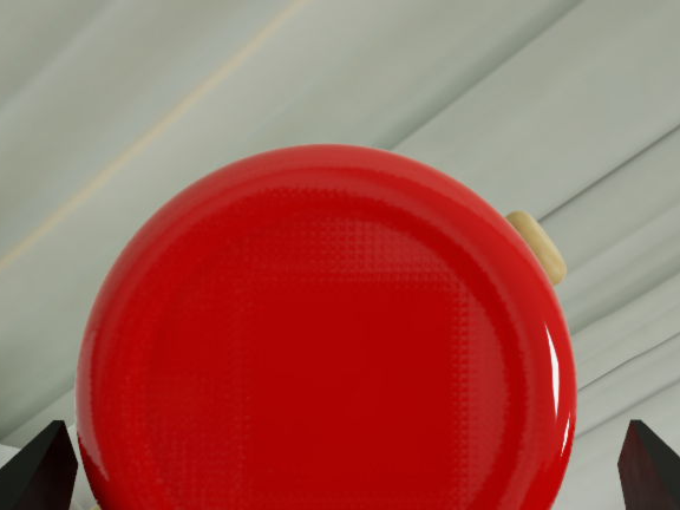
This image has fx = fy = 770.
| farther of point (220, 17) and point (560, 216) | Point (560, 216) |
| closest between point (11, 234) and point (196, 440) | Point (196, 440) |
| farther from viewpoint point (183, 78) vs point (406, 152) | Point (406, 152) |
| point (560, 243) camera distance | 0.449 m |
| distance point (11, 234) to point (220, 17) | 0.129 m |
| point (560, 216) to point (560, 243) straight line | 0.023 m |
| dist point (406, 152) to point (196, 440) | 0.268 m |
